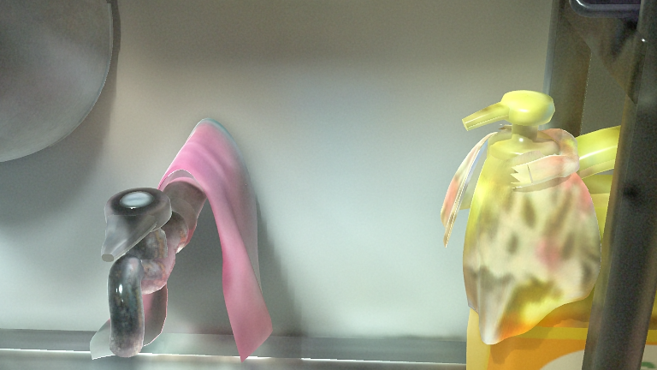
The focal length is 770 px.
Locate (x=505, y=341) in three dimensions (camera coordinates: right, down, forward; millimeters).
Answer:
(112, 99, 487)

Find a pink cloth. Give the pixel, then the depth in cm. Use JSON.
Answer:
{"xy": [224, 174], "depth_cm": 58.7}

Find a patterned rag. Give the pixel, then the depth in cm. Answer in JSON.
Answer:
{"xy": [552, 247], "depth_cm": 44.9}

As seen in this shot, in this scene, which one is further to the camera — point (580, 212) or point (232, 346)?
point (232, 346)

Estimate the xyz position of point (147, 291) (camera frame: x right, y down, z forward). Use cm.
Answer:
(-10.8, 6.3, 45.6)

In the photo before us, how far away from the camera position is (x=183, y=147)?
57.4 centimetres

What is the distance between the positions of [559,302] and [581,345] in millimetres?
44

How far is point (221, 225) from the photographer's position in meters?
0.558

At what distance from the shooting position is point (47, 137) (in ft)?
2.041

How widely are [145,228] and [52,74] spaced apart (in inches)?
7.97

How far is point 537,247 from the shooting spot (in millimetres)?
451

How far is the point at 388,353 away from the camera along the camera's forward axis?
69.3cm

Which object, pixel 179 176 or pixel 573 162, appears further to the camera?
pixel 179 176

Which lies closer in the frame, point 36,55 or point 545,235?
point 545,235

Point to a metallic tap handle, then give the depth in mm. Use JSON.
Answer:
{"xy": [149, 207], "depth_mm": 438}

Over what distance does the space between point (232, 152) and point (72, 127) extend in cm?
13.6

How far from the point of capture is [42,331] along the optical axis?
0.728 m

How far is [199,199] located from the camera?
0.536m

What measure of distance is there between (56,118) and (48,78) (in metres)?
0.047

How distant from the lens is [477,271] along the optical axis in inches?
18.64
